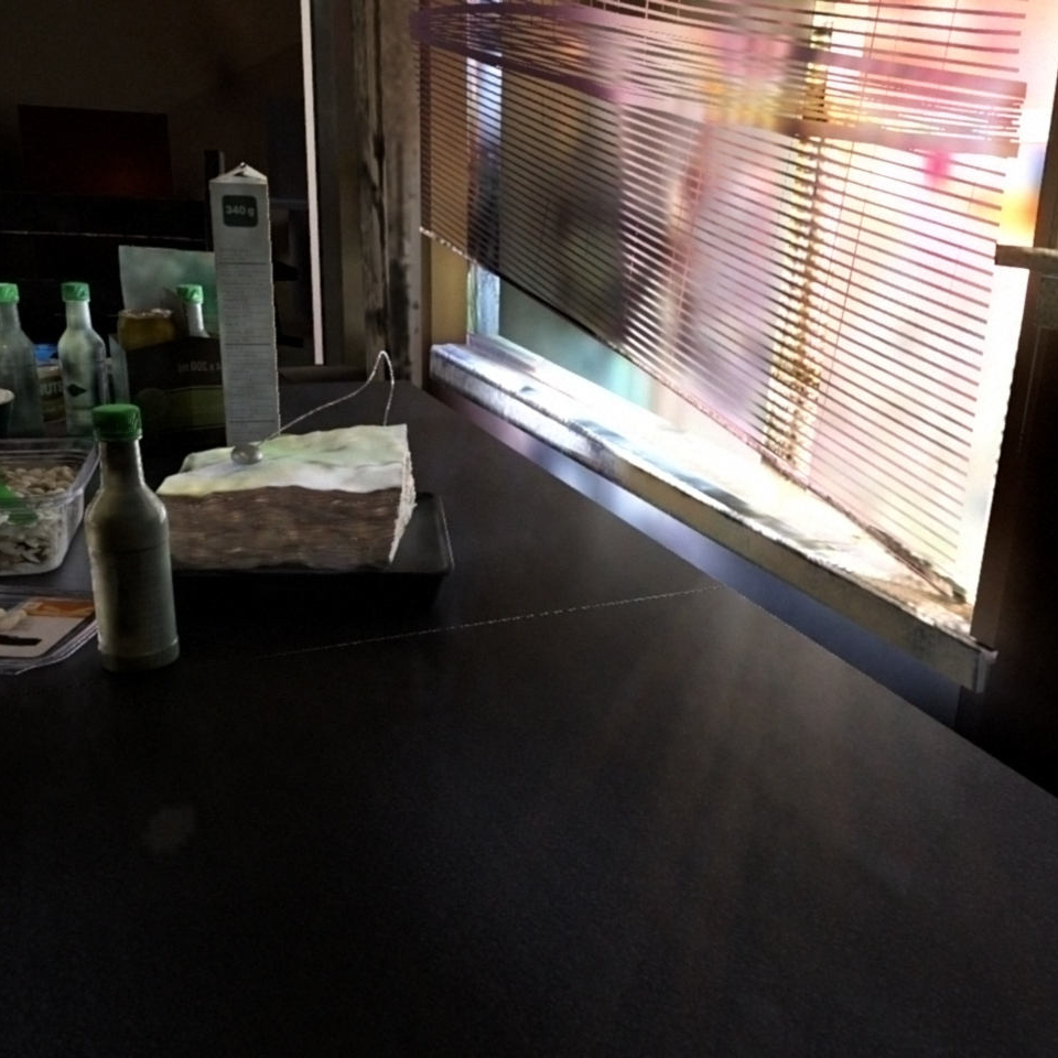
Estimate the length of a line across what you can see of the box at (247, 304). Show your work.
Physical span: about 4.6 cm
Opposite edges: (218, 306), (273, 303)
Span in pixels = sqrt((273 - 218)^2 + (306 - 303)^2) = 55 px
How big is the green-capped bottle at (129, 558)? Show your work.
Physical span: about 14.8 cm
Opposite edges: (116, 438), (142, 672)
Span in pixels = sqrt((142 - 116)^2 + (672 - 438)^2) = 235 px
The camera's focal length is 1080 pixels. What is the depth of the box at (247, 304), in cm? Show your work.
Depth = focal length * physical span / span in pixels = 1080 * 4.6 / 55 = 90.3 cm
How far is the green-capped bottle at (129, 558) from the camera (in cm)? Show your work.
Depth = focal length * physical span / span in pixels = 1080 * 14.8 / 235 = 68.0 cm
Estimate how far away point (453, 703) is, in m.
0.669
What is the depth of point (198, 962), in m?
0.447
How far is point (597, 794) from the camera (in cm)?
58.1
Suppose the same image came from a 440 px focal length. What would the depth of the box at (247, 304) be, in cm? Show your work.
Depth = focal length * physical span / span in pixels = 440 * 4.6 / 55 = 36.8 cm
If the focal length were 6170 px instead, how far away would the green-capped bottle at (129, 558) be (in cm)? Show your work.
Depth = focal length * physical span / span in pixels = 6170 * 14.8 / 235 = 388.6 cm
